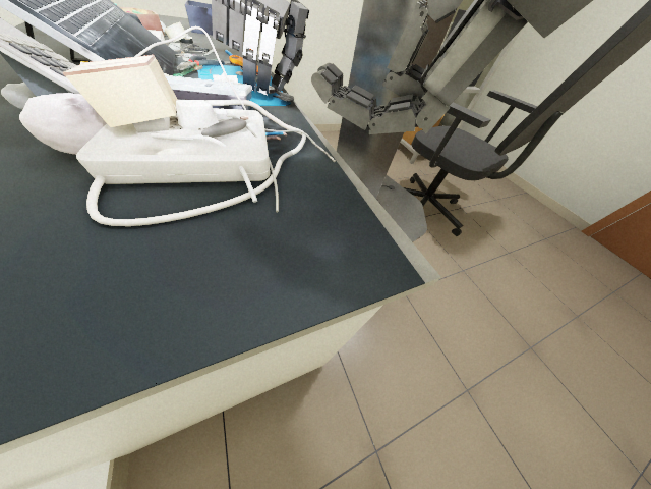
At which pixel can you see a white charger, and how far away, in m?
(198,119), 0.289 m

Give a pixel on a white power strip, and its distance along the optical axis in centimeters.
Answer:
(126, 163), 24.3 centimeters

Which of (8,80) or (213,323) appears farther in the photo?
(8,80)

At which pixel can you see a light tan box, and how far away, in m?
(132,80), 0.233 m

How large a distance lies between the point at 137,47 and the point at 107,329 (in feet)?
2.058

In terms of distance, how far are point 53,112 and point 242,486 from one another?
949 mm

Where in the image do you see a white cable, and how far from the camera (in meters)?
[92, 211], 0.223 meters

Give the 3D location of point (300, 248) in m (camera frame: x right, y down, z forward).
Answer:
(-0.030, 0.004, 0.241)

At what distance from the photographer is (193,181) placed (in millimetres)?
281

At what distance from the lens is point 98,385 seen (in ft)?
0.473

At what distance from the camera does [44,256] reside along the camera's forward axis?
194 millimetres

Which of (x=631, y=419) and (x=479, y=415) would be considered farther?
(x=631, y=419)

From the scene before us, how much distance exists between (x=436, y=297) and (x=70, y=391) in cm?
122.6

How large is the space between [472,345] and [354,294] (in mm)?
1071

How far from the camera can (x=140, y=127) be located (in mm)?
268

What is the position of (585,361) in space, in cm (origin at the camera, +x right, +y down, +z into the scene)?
(126.0, 56.5, 97.3)

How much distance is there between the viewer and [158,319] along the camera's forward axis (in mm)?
175

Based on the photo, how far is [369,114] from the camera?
0.237 metres

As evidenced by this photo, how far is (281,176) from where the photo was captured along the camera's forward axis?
320 millimetres

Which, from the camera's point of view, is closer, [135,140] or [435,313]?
[135,140]

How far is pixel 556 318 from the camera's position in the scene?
3.603ft
